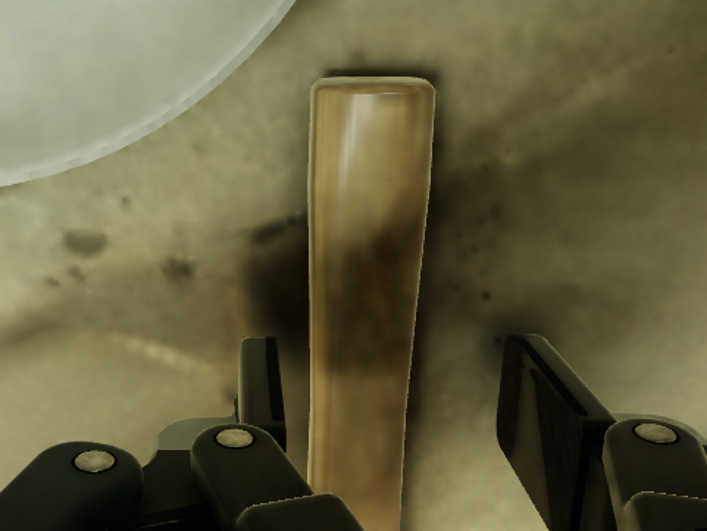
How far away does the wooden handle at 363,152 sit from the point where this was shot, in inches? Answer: 7.1 inches.
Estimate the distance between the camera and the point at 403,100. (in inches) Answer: 7.0 inches.
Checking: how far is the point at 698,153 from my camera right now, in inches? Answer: 8.2 inches.
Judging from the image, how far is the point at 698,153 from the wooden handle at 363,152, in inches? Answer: 2.9 inches.
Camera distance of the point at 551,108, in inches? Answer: 7.9 inches.
